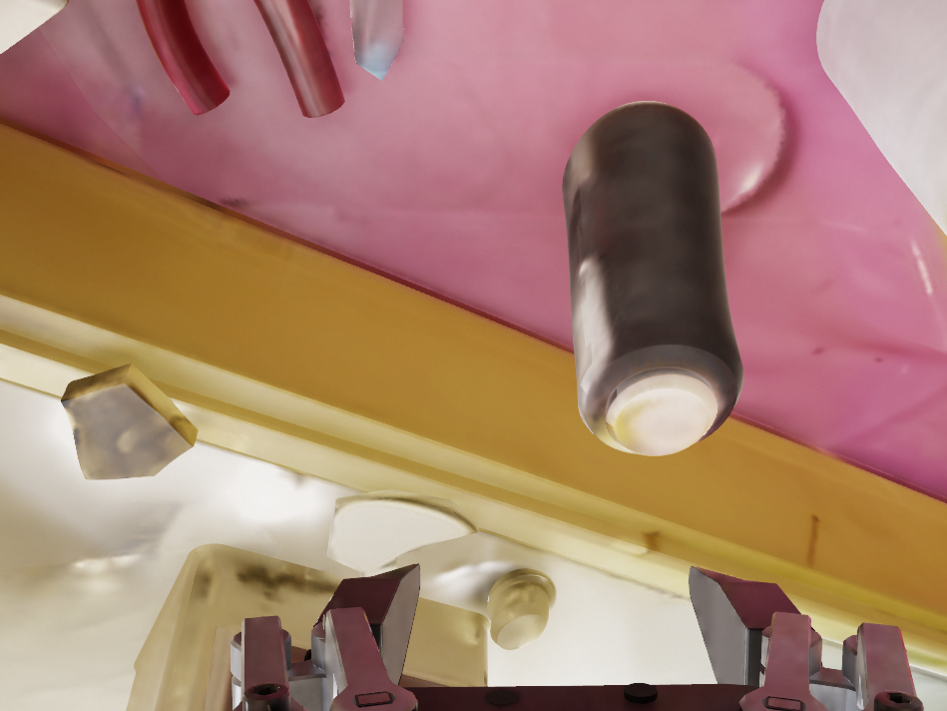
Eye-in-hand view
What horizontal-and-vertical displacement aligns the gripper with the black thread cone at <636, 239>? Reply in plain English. Slide 2.3 cm to the right and 8.3 cm up.
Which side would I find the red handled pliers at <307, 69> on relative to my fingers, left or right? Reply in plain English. My answer: left.
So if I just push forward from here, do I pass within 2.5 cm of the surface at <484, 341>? no
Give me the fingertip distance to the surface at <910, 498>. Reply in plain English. It measures 24.2 cm.
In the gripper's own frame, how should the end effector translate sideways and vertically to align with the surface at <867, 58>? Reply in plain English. The sideways and vertical offset from the gripper's axis to the surface at <867, 58> is 8.1 cm to the right and 12.8 cm up.
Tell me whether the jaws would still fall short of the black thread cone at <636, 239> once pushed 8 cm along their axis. no
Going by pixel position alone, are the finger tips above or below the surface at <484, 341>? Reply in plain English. The finger tips appear below the surface at <484, 341> in the frame.
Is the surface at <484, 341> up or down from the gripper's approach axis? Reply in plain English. In the gripper frame, pointing straight at the surface at <484, 341> requires the gripper to move up.
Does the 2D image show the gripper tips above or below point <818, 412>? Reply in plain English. In the 2D image, the gripper tips are below point <818, 412>.
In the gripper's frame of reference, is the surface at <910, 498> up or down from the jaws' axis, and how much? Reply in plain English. The gripper's vertical error to the surface at <910, 498>, expressed in its own frame, is 2.3 cm down.
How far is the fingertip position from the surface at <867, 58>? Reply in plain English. Roughly 15.4 cm.
